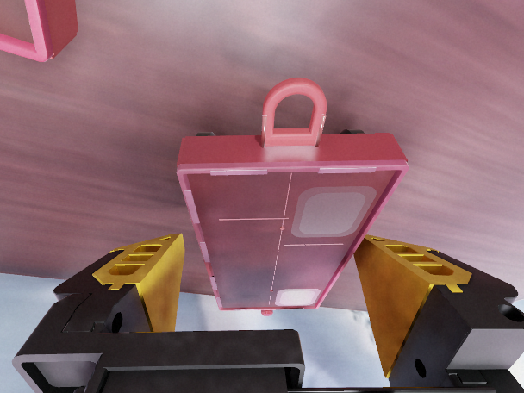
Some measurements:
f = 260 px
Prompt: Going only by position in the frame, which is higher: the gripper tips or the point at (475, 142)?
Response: The point at (475, 142)

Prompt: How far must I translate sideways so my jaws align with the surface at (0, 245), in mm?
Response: left 203

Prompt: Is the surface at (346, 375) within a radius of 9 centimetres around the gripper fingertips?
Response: No

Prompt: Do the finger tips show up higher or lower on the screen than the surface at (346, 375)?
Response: Higher

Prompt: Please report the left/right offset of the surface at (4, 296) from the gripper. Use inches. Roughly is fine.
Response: left 9

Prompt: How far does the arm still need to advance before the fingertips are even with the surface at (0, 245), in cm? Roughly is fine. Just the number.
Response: 4

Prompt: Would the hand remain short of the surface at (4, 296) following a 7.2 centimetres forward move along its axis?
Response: No

